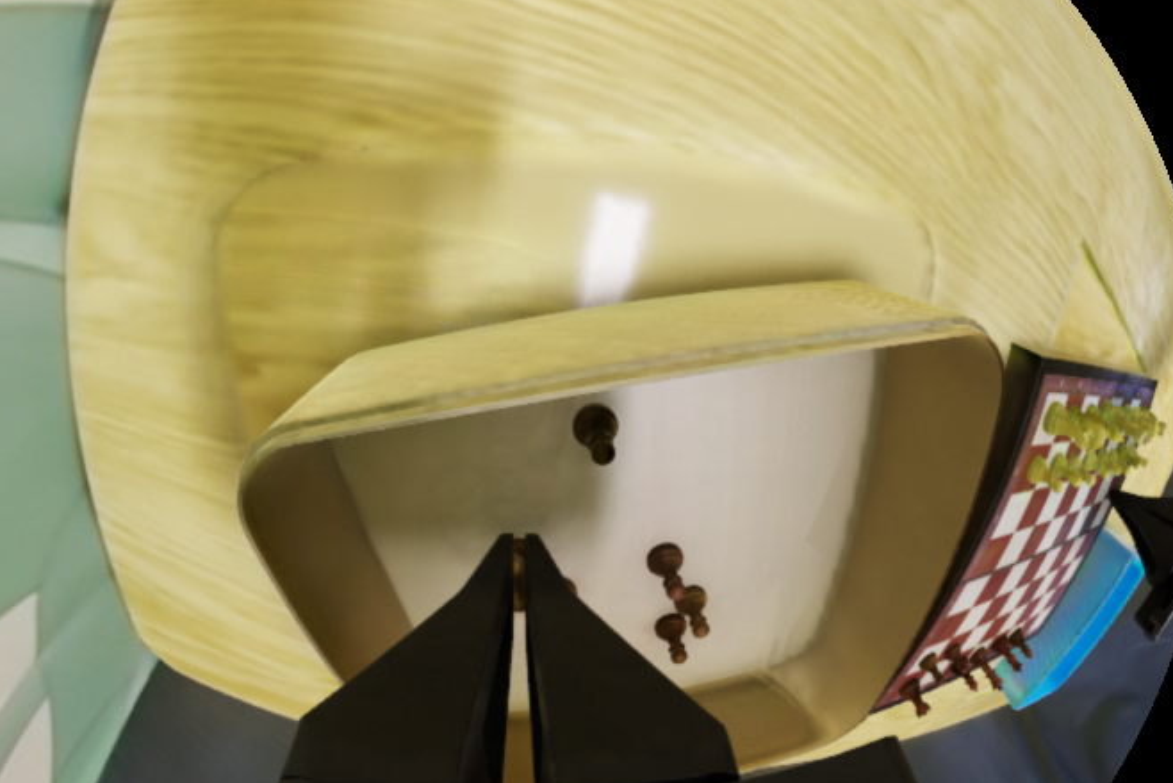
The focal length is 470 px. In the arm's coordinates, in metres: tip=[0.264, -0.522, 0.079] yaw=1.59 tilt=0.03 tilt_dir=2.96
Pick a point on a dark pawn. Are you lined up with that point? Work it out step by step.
Dark pawn: pixel (590, 432)
Where the gripper would land: (520, 484)
Error right in the picture ~ 0.019 m
Error up in the picture ~ 0.023 m
Picture right, in the arm's axes = (cos(yaw), sin(yaw)) = (cos(1.59), sin(1.59)) = (-0.019, 1.000)
Picture up, in the arm's axes = (-sin(yaw), cos(yaw)) = (-1.000, -0.019)
Move = error right * picture right + error up * picture up = 0.019 * (-0.019, 1.000) + 0.023 * (-1.000, -0.019) = (-0.023, 0.019) m
Goal = tip + move = (0.264, -0.522) + (-0.023, 0.019) = (0.241, -0.503) m
Length of the move = sqrt((-0.023)**2 + 0.019**2) = 0.030 m
Lined up (within 0.02 m)? 0.030 >= 0.02, so no
